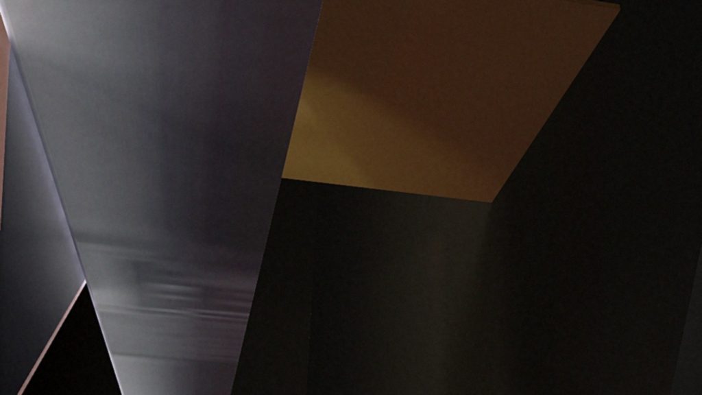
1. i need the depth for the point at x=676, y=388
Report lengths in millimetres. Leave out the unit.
67
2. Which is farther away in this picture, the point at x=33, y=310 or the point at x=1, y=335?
point at x=33, y=310
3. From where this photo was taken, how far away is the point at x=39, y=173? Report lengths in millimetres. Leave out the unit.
159
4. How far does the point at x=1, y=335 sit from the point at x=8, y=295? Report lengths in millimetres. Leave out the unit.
7
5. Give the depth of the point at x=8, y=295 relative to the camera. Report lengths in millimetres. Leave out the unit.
146
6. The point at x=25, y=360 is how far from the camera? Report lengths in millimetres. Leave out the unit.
165
